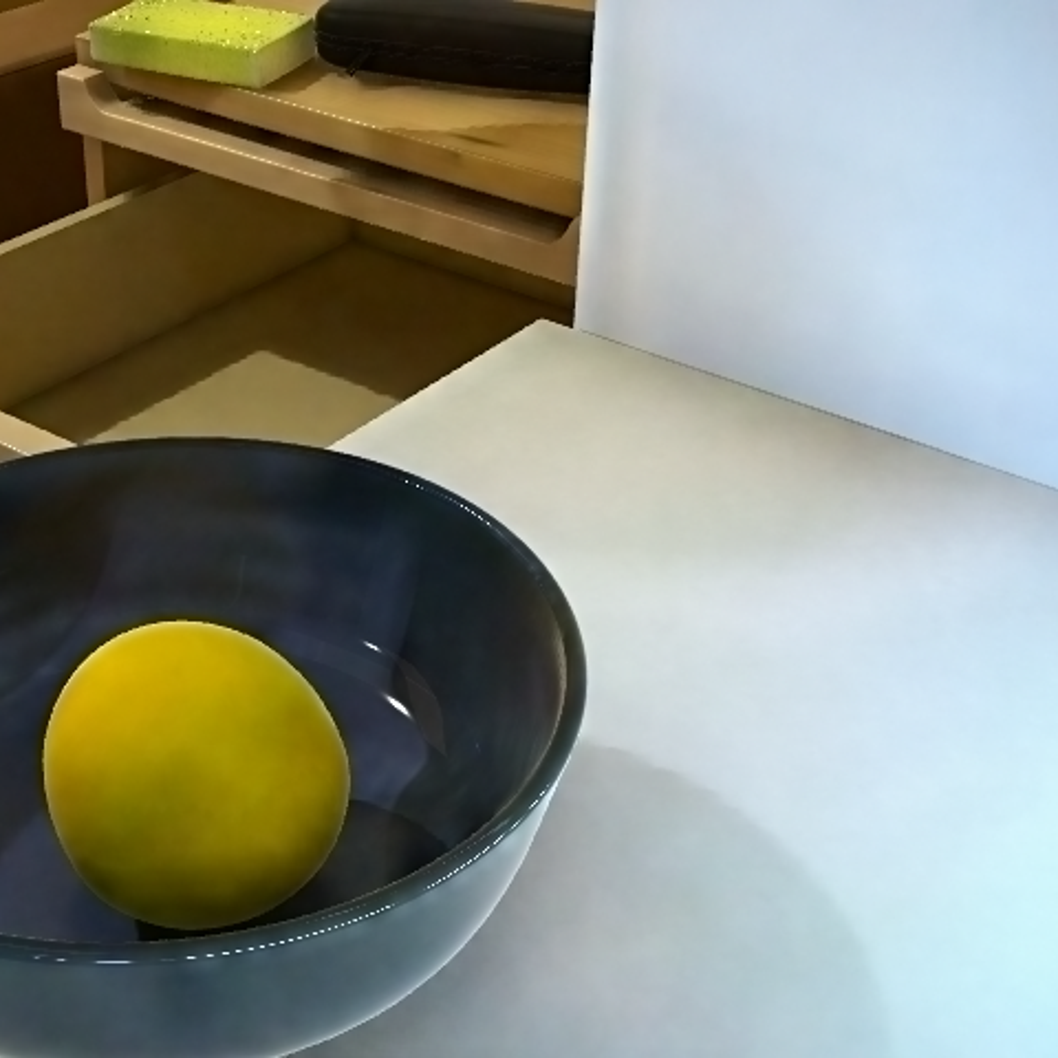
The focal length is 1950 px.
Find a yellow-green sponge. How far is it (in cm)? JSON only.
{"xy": [247, 49], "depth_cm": 107.2}
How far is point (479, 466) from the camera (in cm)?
63.2
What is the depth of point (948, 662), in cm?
54.2
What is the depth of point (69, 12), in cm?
133.4
